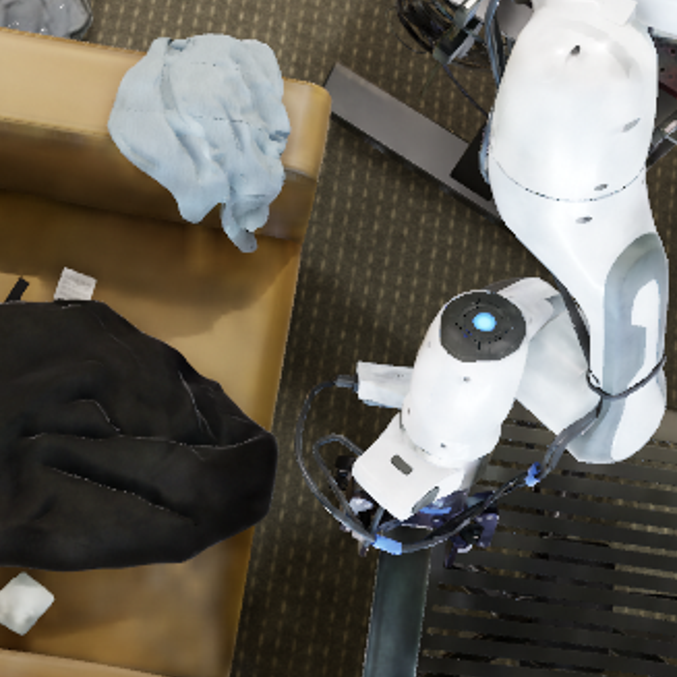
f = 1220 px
> Let me know the depth of the black cloth near (100, 452). [m]
1.34
> Let me know the depth of the spot at pixel (179, 675). [m]
1.44
> Let me know the depth of the spot at pixel (404, 452). [m]
1.07
> Let me know the depth of the spot at pixel (23, 371). [m]
1.38
> Let me know the depth of the spot at pixel (557, 673). [m]
1.49
> Let me know the depth of the spot at pixel (396, 332). [m]
1.98
